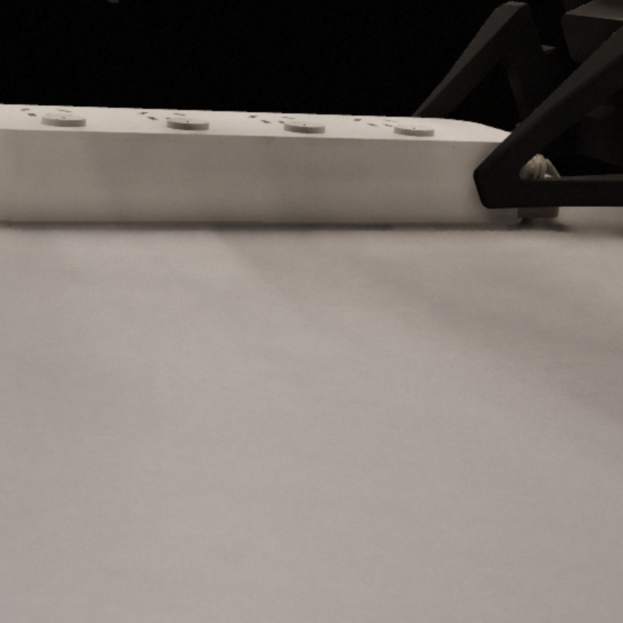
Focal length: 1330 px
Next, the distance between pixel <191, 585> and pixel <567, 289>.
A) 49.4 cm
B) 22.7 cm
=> B) 22.7 cm
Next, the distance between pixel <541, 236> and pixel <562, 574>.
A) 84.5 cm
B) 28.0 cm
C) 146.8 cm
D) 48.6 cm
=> B) 28.0 cm
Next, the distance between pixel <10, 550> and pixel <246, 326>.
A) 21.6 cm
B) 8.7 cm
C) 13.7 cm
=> C) 13.7 cm
